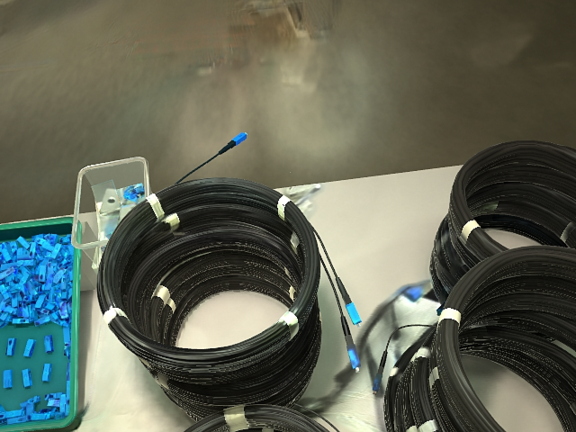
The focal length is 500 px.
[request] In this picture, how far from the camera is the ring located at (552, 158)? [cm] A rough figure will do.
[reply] Around 78 cm.
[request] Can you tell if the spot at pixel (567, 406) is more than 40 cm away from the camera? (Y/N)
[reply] Y
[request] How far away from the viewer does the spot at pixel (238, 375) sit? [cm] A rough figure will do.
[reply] About 57 cm.
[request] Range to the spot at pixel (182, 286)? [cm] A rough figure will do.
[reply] Close to 81 cm.
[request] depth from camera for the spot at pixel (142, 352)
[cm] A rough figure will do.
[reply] I'd say 54 cm.
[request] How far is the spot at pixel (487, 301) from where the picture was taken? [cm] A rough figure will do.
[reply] That's 61 cm.
